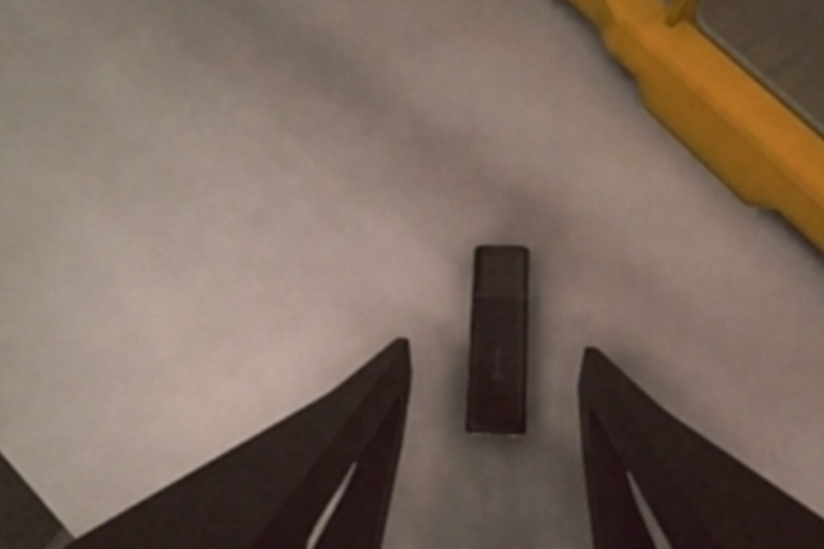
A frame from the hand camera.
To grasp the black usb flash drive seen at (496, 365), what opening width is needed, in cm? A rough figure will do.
2 centimetres.

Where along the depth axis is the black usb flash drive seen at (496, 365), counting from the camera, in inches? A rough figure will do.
5 inches.

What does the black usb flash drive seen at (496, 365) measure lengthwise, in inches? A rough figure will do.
2 inches.

